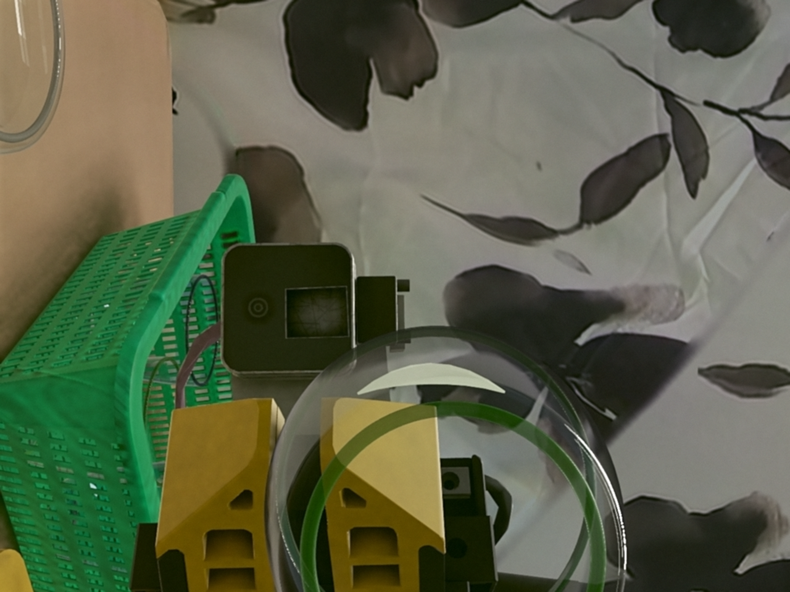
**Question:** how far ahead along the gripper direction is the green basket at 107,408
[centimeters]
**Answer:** about 27.7 cm

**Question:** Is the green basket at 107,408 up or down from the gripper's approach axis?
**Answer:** down

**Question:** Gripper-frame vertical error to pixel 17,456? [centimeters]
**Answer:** down: 20.9 cm

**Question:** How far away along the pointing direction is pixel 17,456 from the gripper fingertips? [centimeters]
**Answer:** about 29.0 cm

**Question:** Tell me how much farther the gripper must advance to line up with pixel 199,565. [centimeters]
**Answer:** about 7.3 cm

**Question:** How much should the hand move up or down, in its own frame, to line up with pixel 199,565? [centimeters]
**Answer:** down: 6.9 cm

